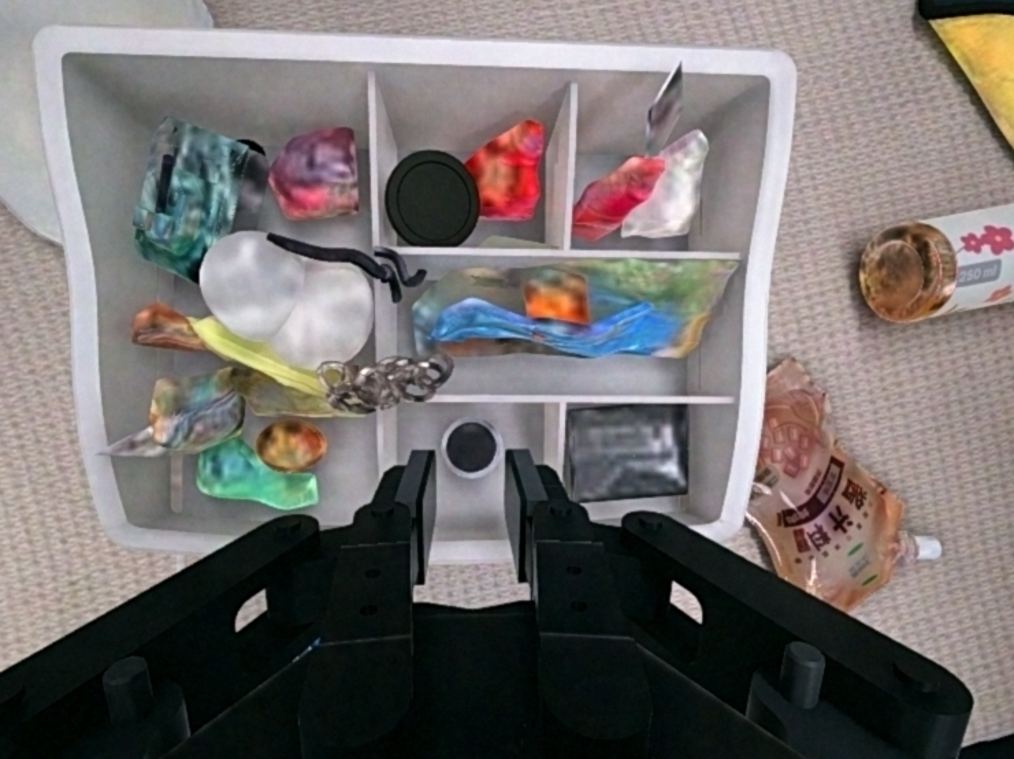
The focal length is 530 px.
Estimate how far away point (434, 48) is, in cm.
14.5
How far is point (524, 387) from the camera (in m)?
0.202
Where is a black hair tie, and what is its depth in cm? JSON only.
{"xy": [296, 246], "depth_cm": 14.4}
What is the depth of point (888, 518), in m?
0.390
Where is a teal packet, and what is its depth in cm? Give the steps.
Position in the image: (203, 198)
Edge pixels: (181, 276), (216, 134)
Span in the image = √((216 − 181)² + (276 − 134)²) = 146 px
Real span ≈ 4.5 cm
Distance = focal length × real span / span in the image = 530 × 4.5 / 146 = 16.3 cm
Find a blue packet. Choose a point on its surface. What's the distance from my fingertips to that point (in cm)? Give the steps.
Where the fingertips would meet: at (470, 489), depth ≈ 15.4 cm
Blue packet: at (591, 300), depth ≈ 17.7 cm
Forward = object depth − fingertip depth = 17.7 − 15.4 = 2.3 cm
Right of the fingertips ≈ 4.0 cm
Down from the fingertips ≈ -5.9 cm
Distance = √(forward² + right² + down²) = √(2.3² + 4.0² + (-5.9)²) = 7.5 cm
